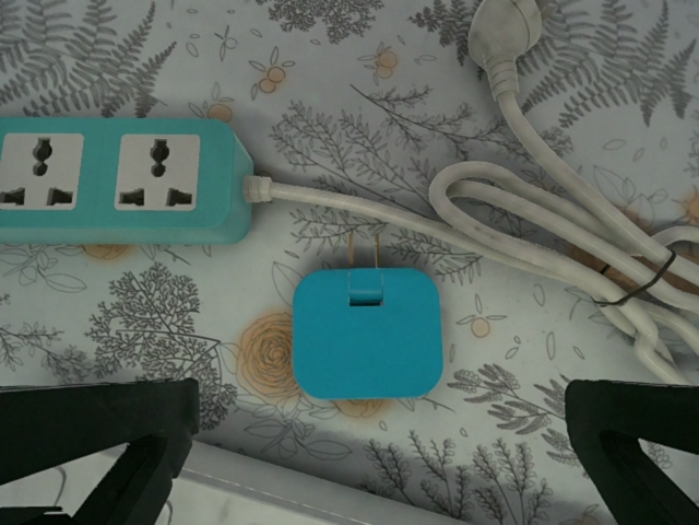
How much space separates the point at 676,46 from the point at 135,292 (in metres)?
0.315

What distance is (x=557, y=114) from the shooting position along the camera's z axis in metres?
0.191

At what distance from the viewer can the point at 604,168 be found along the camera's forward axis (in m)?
0.186

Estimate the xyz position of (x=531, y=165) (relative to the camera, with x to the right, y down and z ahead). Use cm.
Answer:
(9.4, -5.0, 18.6)

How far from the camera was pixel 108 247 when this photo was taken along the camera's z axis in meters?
0.177

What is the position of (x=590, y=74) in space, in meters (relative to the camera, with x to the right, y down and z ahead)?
(0.131, -0.102, 0.194)

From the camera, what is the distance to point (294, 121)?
0.618 ft

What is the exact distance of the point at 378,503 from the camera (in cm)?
15.3

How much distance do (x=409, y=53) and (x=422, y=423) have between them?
0.626ft

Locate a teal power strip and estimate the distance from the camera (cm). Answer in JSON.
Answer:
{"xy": [60, 186], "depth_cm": 14.9}

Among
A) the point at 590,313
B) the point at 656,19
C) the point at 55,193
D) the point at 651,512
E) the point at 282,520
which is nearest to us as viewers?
the point at 651,512

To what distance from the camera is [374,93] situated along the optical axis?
0.191 metres

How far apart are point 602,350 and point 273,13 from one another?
0.801 ft

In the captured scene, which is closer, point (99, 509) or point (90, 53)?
point (99, 509)

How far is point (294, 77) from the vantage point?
192mm

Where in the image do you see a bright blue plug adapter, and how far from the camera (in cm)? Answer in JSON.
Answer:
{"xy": [322, 337], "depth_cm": 15.6}

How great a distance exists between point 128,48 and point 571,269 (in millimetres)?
245

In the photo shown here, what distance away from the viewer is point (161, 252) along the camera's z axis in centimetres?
17.7
